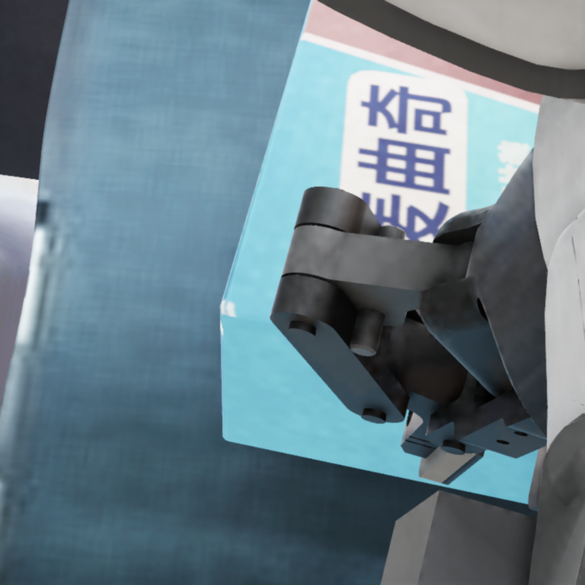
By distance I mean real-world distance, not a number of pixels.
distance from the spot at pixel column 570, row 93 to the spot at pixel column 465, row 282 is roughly 14 cm
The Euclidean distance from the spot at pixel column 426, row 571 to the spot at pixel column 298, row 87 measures 24 cm.
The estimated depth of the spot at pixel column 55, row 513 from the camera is 47 cm.
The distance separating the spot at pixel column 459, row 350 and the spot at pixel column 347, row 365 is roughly 3 cm.
